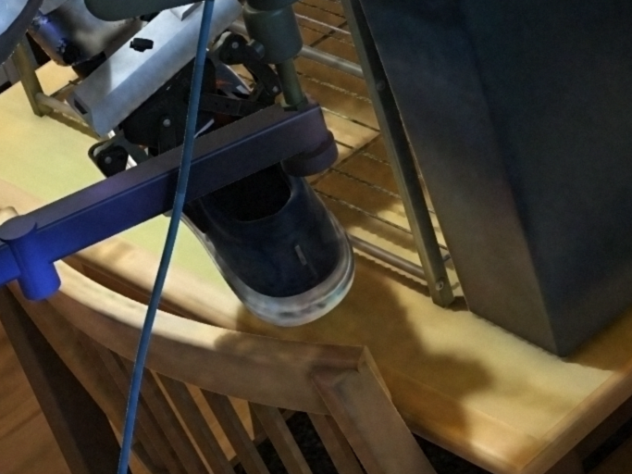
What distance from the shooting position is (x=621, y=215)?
1629 millimetres

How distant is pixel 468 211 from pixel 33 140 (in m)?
0.67

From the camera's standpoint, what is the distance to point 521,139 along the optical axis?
60.12 inches

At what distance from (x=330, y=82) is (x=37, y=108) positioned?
314 millimetres

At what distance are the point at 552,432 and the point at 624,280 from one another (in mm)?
148

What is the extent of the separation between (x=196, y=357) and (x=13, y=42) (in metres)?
0.34

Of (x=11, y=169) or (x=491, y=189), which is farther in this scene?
(x=11, y=169)

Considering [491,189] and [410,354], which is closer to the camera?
[491,189]

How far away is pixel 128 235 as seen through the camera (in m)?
1.96

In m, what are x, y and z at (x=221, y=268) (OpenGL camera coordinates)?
(-0.071, -0.024, -1.610)

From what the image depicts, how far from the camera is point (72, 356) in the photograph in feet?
6.37

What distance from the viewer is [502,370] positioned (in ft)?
5.45

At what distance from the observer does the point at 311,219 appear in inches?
60.80

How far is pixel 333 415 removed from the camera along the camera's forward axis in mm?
1592

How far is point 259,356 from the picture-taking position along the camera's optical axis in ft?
5.23

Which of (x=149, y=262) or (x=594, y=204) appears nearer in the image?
(x=594, y=204)

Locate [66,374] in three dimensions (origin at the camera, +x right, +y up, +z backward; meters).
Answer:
(-0.274, -0.151, -2.336)
